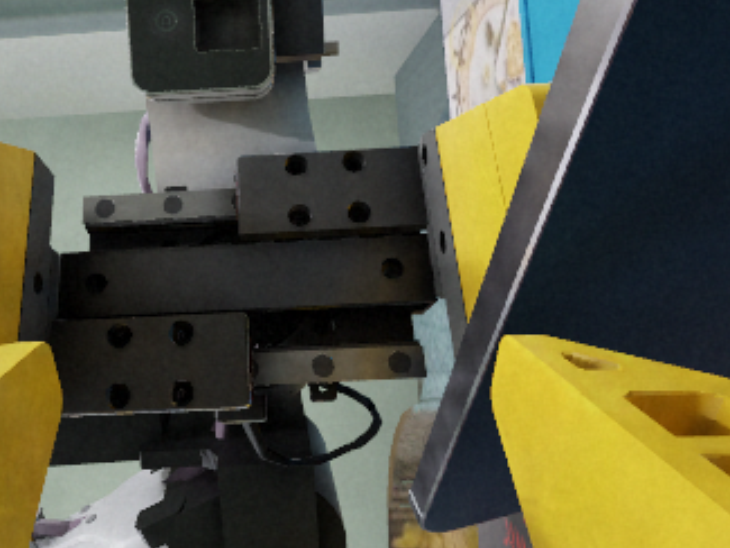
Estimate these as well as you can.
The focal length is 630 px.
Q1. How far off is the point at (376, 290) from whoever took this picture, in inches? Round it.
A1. 7 in

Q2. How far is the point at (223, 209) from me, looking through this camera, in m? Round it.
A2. 0.18 m

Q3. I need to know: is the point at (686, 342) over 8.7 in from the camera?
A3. No

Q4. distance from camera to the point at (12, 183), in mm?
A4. 127 mm

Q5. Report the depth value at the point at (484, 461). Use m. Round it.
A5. 0.15 m

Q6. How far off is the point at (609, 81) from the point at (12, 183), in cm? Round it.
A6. 12 cm

